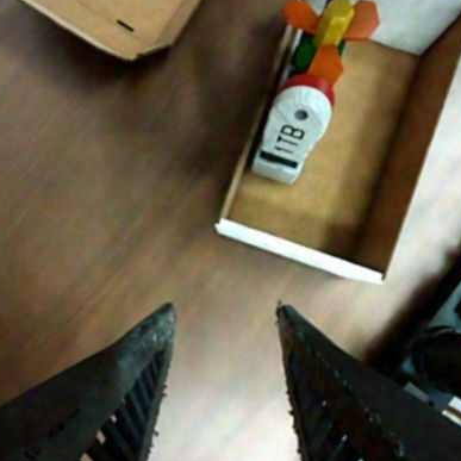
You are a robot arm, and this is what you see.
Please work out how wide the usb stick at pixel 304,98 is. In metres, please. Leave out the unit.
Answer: 0.044
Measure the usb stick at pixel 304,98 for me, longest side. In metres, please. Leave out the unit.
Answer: 0.082
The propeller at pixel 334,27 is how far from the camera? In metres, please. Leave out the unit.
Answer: 0.132
